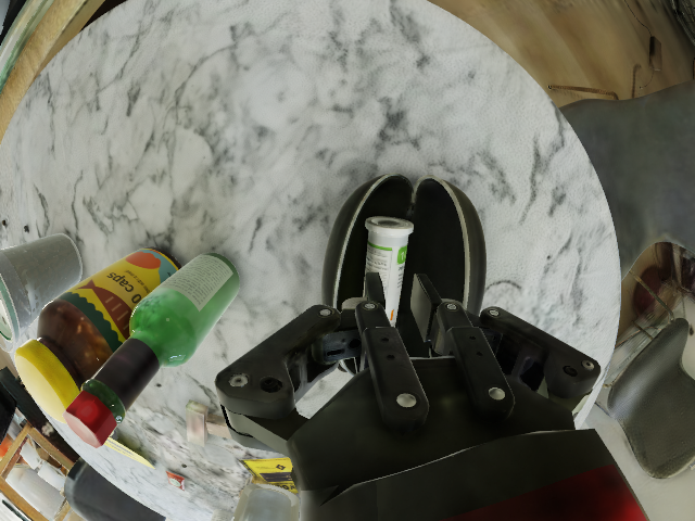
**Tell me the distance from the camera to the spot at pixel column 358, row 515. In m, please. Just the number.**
0.03

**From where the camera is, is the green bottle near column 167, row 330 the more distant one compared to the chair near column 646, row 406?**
no

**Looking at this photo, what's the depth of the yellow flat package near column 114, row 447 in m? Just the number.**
0.36

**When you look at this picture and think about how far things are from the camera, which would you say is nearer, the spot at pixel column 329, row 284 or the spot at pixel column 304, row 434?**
spot at pixel column 304, row 434

